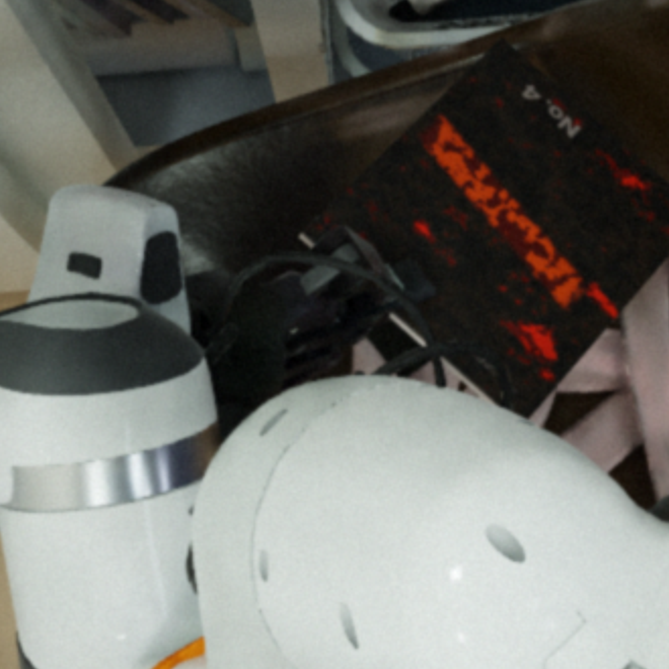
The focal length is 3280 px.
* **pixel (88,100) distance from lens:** 205.5 cm
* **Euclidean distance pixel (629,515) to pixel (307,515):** 10.4 cm
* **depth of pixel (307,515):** 105.1 cm
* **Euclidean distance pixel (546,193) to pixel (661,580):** 66.3 cm
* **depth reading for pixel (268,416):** 110.9 cm
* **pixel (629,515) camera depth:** 102.7 cm
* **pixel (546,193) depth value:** 166.3 cm
